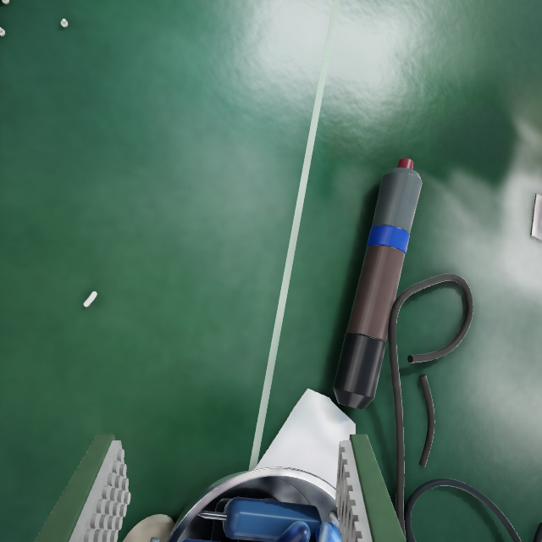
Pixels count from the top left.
the black cord at (515, 535) range from camera:
410 millimeters
camera-nearest of the spot at (59, 373) and the spot at (317, 106):
the spot at (59, 373)
closest between the spot at (15, 47) and the spot at (500, 65):
the spot at (15, 47)
the spot at (342, 527) camera range:
124 millimeters
viewer distance to the spot at (482, 539):
415 millimeters
true distance the spot at (317, 106) to the spot at (500, 65):
217 millimeters
